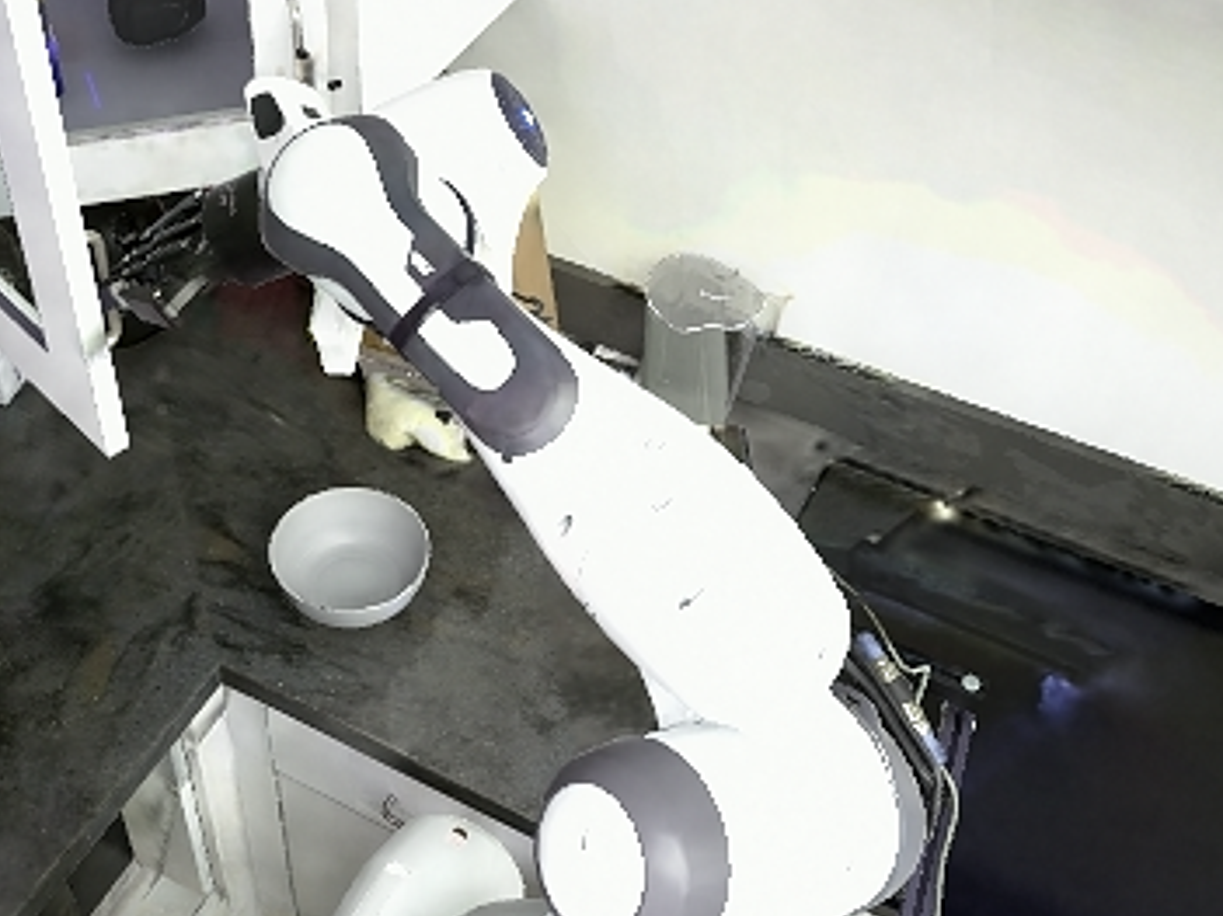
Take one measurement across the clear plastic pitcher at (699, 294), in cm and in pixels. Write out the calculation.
Actual span: about 13.1 cm
Endpoints: (644, 294), (762, 294)
Span in pixels = 762 - 644 = 118 px
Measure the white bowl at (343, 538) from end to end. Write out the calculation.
Actual span: about 17.1 cm
Endpoints: (268, 557), (427, 557)
Span in pixels = 427 - 268 = 159 px
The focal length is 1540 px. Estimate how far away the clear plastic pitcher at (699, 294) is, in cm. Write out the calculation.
Depth = focal length * actual span / span in pixels = 1540 * 13.1 / 118 = 171.0 cm
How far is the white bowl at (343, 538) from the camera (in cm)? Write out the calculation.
Depth = focal length * actual span / span in pixels = 1540 * 17.1 / 159 = 165.6 cm
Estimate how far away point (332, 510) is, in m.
1.697
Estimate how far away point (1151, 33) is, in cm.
134.9
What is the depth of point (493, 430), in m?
0.775
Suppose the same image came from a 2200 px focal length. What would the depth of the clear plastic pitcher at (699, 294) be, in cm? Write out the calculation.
Depth = focal length * actual span / span in pixels = 2200 * 13.1 / 118 = 244.2 cm
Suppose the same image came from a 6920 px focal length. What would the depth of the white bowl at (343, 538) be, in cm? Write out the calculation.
Depth = focal length * actual span / span in pixels = 6920 * 17.1 / 159 = 744.2 cm
